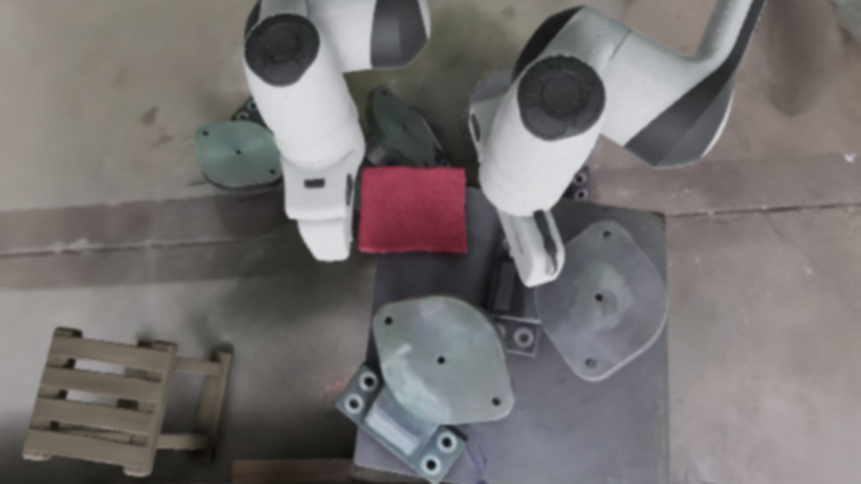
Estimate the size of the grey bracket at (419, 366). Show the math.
Physical span ≈ 15.5 cm
Endpoints: (373, 329), (487, 420)
Apparent span = √((487 − 373)² + (420 − 329)²) = 146 px
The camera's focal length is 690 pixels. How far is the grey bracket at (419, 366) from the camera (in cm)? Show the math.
Distance from the camera = focal length × physical span / apparent span = 690 × 15.5 / 146 = 73.3 cm
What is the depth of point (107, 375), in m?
0.916
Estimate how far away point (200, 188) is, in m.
1.251
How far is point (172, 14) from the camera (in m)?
1.366
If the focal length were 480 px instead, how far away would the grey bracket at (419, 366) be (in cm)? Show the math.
Distance from the camera = focal length × physical span / apparent span = 480 × 15.5 / 146 = 51.0 cm
